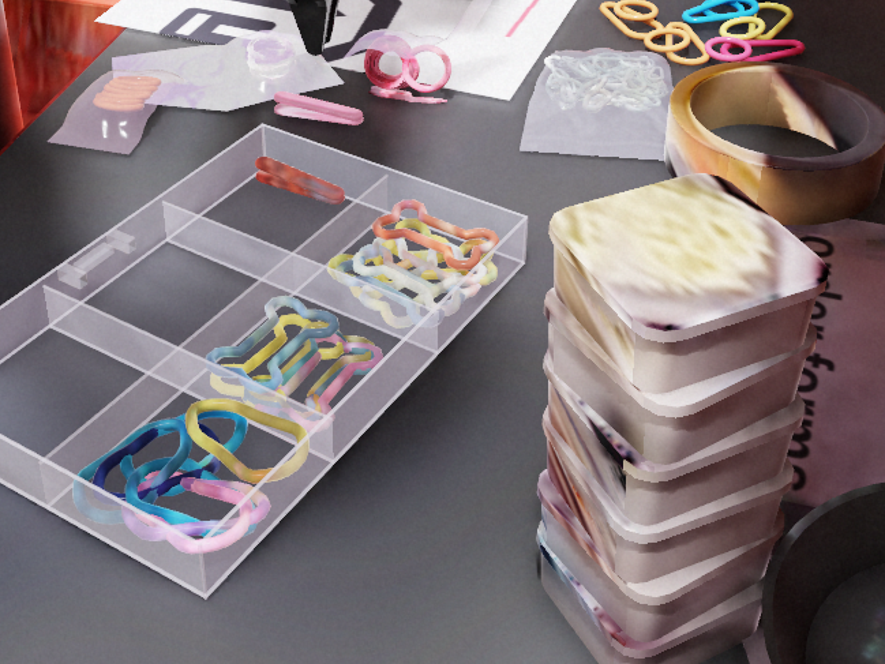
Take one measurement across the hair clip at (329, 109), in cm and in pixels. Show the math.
Actual size ≈ 4.1 cm
Opposite edges: (279, 102), (362, 114)
Size in pixels = √((362 − 279)² + (114 − 102)²) = 84 px
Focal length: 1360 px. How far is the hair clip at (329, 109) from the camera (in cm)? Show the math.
Depth = focal length × actual size ÷ size in pixels = 1360 × 4.1 ÷ 84 = 66.4 cm
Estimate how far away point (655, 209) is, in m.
0.36
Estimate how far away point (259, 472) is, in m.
0.44
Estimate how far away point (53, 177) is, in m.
0.62
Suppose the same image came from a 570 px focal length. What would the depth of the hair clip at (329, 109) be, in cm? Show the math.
Depth = focal length × actual size ÷ size in pixels = 570 × 4.1 ÷ 84 = 27.8 cm
